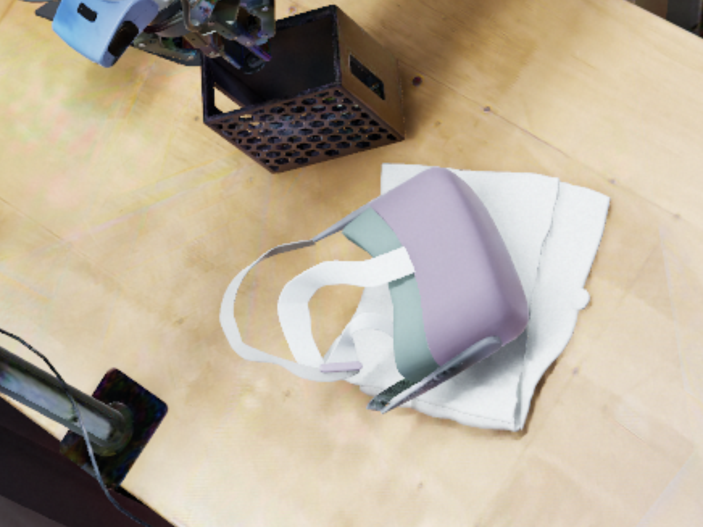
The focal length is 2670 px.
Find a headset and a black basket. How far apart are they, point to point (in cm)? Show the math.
Headset: at (461, 290), depth ≈ 218.1 cm
Black basket: at (321, 37), depth ≈ 233.2 cm
Offset in the image plane ≈ 23.9 cm
Depth offset = 233.2 - 218.1 = 15.1 cm
Straight-line distance = √(offset in the image plane² + depth offset²) = √(23.9² + 15.1²) = 28.3 cm
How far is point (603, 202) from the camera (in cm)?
225.3
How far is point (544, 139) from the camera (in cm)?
230.9
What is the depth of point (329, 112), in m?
2.313
